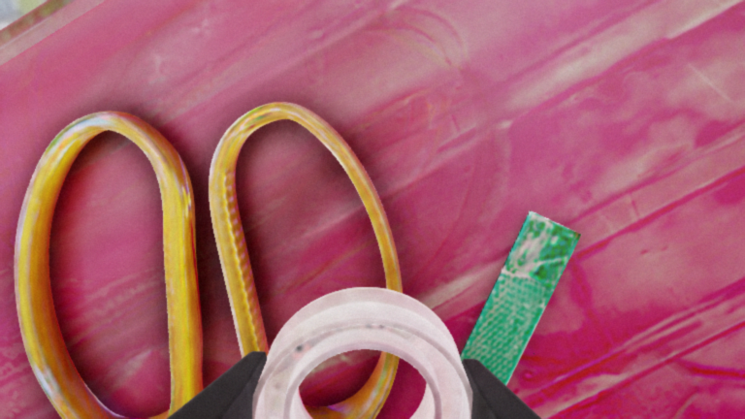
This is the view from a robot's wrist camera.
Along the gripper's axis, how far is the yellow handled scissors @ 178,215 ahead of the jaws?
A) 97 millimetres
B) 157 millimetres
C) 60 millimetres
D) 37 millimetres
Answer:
D) 37 millimetres
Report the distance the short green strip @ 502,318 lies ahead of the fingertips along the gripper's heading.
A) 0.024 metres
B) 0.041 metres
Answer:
B) 0.041 metres
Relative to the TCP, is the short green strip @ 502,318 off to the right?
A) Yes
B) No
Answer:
A) Yes
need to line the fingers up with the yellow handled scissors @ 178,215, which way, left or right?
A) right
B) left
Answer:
B) left
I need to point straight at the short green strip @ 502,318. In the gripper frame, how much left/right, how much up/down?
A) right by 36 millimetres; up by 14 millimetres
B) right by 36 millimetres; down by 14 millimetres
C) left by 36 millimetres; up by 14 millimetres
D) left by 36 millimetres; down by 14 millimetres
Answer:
B) right by 36 millimetres; down by 14 millimetres
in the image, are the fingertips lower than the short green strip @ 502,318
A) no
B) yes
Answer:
B) yes
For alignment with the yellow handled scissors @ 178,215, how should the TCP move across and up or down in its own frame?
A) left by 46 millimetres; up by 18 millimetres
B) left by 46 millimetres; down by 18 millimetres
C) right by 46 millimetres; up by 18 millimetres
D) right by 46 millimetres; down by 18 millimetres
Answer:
A) left by 46 millimetres; up by 18 millimetres
